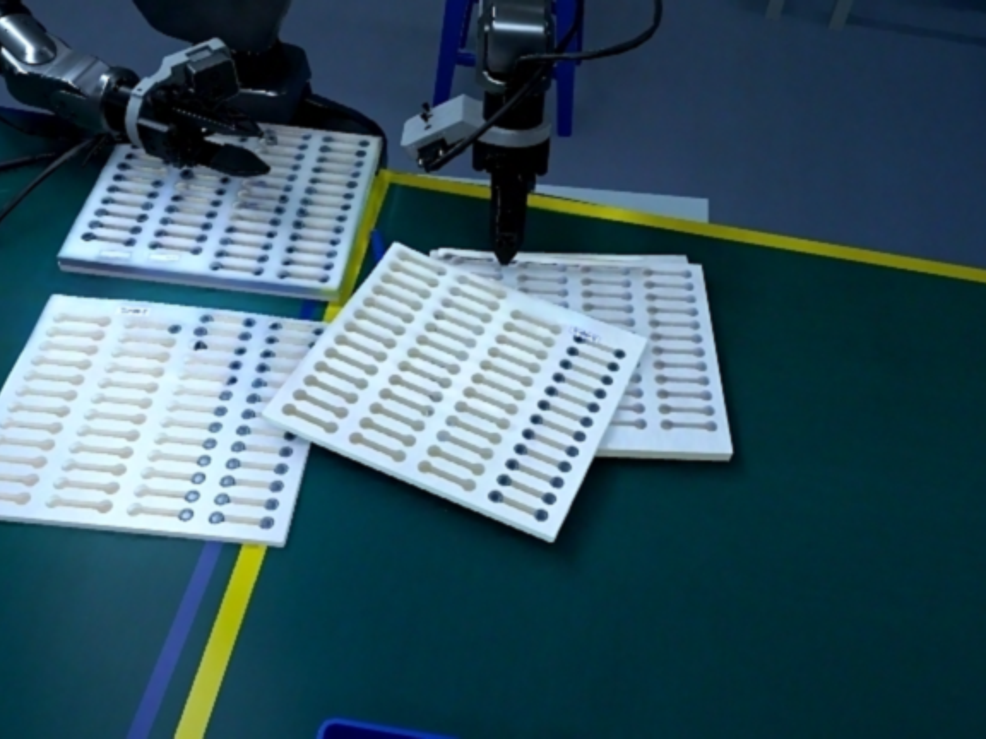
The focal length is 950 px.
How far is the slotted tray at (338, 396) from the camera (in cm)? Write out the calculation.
Real size ≈ 24.2 cm
Edge pixels: (329, 326), (600, 441)
Size in the image = √((600 - 329)² + (441 - 326)²) = 294 px
Distance = focal length × real size / size in the image = 950 × 24.2 / 294 = 78.2 cm
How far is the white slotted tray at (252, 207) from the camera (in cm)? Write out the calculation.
Real size ≈ 24.6 cm
Edge pixels: (94, 186), (362, 218)
Size in the image = √((362 - 94)² + (218 - 186)²) = 270 px
Distance = focal length × real size / size in the image = 950 × 24.6 / 270 = 86.6 cm
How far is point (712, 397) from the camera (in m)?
0.79
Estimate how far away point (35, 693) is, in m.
0.61
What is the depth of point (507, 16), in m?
0.70
